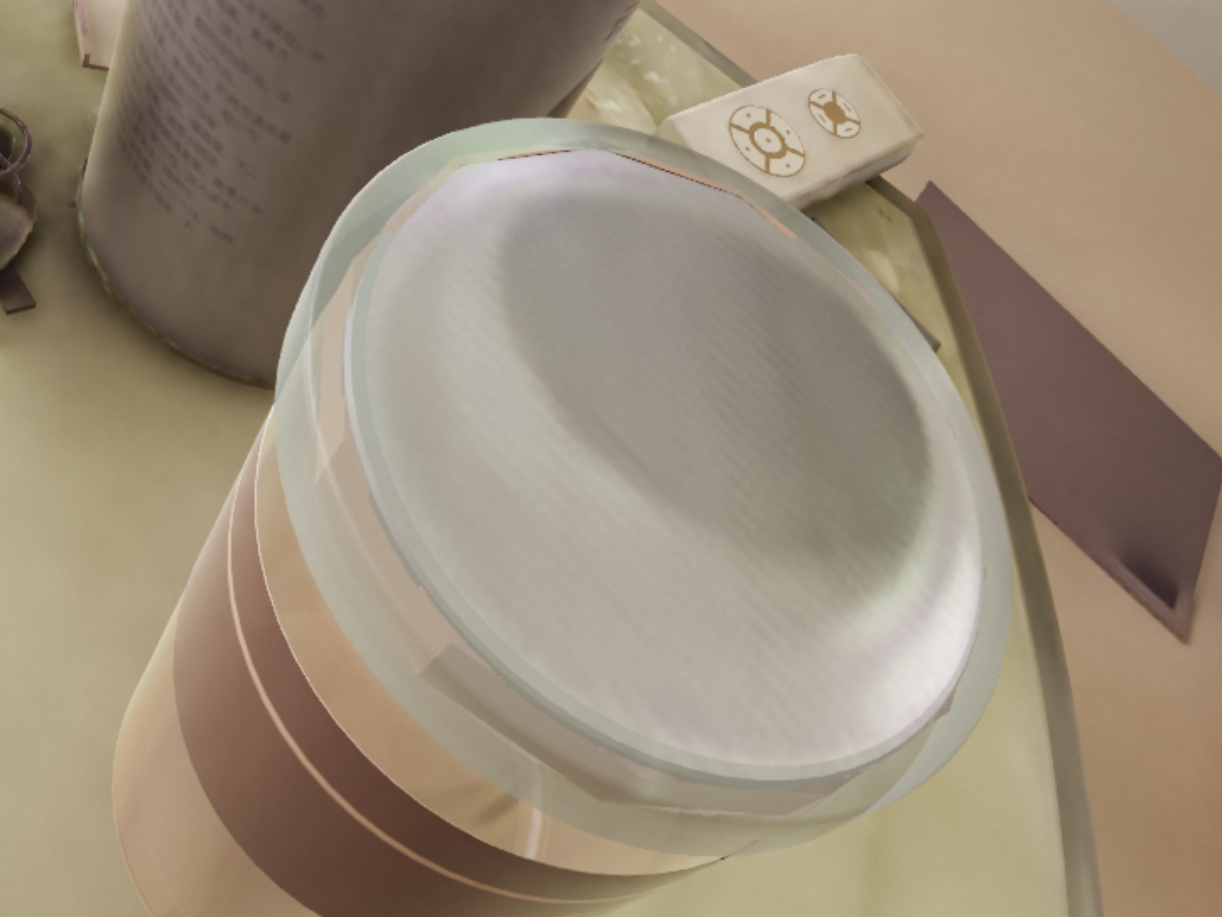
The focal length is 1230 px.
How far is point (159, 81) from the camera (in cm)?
26.0
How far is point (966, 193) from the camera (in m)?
2.086
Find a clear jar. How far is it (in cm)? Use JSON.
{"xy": [684, 475], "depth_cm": 15.9}
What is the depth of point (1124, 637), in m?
1.733
